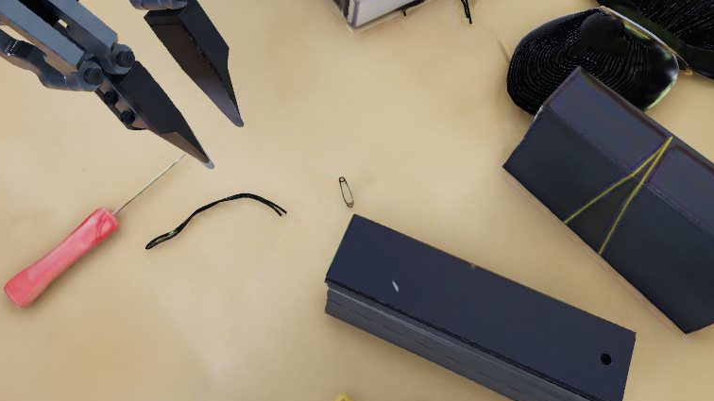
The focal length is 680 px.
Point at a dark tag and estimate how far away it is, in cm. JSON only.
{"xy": [485, 304], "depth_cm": 28.5}
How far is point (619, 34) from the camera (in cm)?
39.8
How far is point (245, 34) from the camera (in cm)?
43.9
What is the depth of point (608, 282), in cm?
36.8
